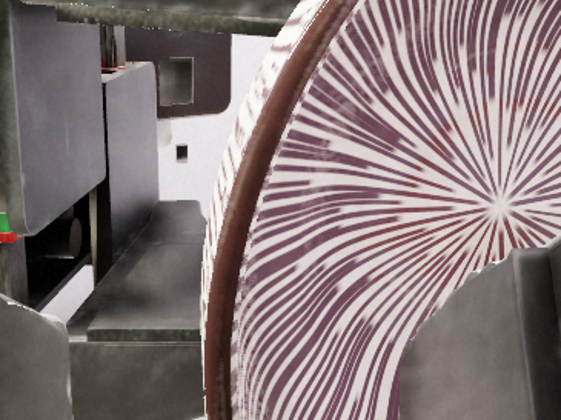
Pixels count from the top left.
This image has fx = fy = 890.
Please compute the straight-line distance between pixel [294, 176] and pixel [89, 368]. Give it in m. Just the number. 0.066
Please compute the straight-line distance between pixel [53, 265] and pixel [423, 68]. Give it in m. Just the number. 0.124
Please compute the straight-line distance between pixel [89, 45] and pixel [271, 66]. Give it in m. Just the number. 0.112
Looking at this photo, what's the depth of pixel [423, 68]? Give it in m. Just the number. 0.125
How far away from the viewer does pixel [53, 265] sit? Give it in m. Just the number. 0.218
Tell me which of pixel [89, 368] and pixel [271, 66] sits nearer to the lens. pixel [271, 66]
